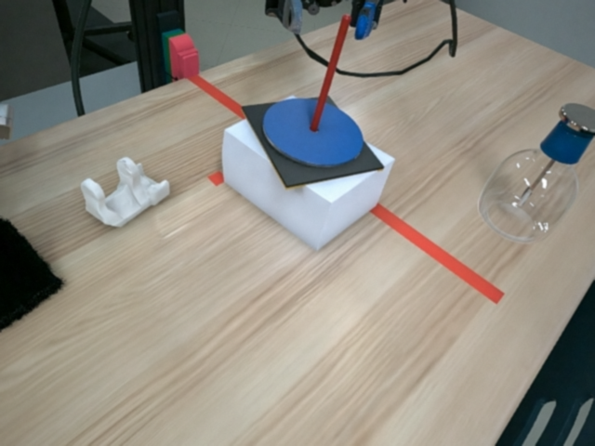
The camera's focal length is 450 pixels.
What's the camera depth reading for the red rod seen at (318, 115)?
A: 832 millimetres B: 469 millimetres C: 265 millimetres D: 1474 millimetres
Answer:
B: 469 millimetres
I'd like the distance from the camera to the slab seen at (293, 179).
A: 440 millimetres B: 242 millimetres
Answer:
A: 440 millimetres
How much distance separates the camera from the white box seen at (312, 221)?
A: 813 millimetres B: 467 millimetres
Answer:
B: 467 millimetres
Tell me the distance between the camera and the blue stopper seen at (570, 150).
A: 455 millimetres B: 1801 millimetres C: 905 millimetres D: 228 millimetres
Answer:
A: 455 millimetres
